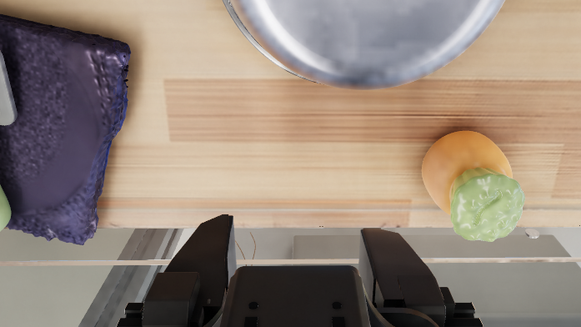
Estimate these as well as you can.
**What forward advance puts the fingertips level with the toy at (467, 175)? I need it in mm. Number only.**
26

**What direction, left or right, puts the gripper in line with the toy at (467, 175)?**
right

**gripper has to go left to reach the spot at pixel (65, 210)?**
Yes

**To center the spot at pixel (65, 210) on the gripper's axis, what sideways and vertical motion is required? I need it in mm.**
left by 108, then down by 10

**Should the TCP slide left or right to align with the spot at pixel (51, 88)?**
left

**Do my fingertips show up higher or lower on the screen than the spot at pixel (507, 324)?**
Higher

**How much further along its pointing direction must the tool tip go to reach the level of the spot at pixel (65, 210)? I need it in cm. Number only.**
4.3

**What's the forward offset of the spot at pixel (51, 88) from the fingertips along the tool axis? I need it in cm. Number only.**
4.3

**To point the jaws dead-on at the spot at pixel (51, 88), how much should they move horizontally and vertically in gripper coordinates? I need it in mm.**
left by 103, then up by 48

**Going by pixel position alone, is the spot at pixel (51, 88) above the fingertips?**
Yes

